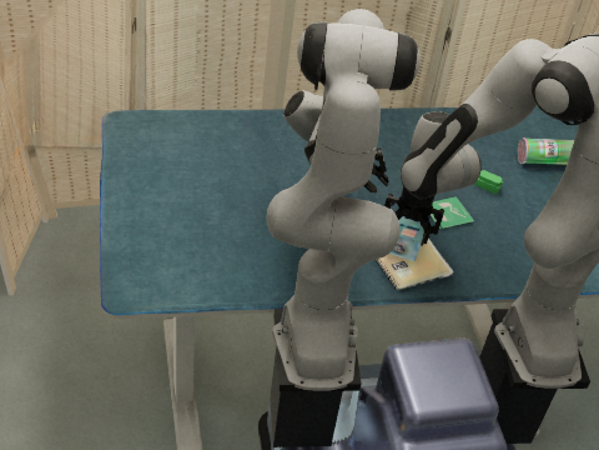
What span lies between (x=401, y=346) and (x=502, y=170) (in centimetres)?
71.8

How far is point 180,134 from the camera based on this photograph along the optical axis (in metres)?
2.487

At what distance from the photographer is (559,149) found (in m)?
2.493

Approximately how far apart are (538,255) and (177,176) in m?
0.976

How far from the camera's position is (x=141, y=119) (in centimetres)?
251.7

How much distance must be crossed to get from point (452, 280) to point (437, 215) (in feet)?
0.540

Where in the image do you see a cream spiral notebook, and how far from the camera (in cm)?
(397, 265), 220.4 cm

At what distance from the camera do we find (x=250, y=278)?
2150 millimetres

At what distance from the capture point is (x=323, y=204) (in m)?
1.712

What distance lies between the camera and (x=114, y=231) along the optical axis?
221.4cm

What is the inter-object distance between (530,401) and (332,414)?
0.464 m

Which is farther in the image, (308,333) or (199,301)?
(199,301)

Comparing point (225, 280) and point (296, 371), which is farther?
point (225, 280)

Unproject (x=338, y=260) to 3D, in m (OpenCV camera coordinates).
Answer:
(0.076, 0.069, 1.800)

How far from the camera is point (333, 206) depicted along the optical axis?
1.755 meters

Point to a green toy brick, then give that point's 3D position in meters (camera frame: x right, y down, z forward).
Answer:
[492, 186], at (0.502, -0.099, 2.425)

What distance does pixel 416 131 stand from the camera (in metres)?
2.039

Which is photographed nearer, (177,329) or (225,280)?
(225,280)

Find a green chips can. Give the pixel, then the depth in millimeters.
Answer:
(550, 146), 2492 millimeters

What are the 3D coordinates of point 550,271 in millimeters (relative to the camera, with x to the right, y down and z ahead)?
(516, 96, 1910)
